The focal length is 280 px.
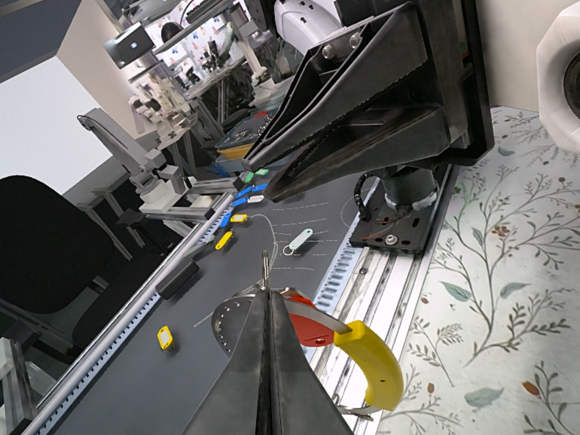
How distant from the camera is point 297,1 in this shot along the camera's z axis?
13.99 inches

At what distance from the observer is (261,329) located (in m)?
0.079

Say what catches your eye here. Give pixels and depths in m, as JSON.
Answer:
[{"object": "black block", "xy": [178, 272], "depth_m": 0.544}]

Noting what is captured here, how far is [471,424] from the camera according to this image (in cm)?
23.0

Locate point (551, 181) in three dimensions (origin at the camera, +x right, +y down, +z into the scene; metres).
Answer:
(0.308, -0.042, 0.355)

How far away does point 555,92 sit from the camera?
0.078 meters

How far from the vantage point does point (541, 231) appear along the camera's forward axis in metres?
0.318

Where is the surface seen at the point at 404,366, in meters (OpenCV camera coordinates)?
(0.109, 0.145, 0.279)

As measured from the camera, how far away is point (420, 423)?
24.3 cm

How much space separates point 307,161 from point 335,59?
5.0 centimetres

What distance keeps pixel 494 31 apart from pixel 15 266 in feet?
5.280

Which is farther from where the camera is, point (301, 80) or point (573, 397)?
point (573, 397)

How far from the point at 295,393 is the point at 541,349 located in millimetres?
287

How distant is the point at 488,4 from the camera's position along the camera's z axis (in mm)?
107

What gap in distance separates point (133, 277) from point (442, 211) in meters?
1.362

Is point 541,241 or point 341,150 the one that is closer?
point 341,150

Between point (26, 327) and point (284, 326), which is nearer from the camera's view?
point (284, 326)

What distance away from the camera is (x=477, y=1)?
112mm
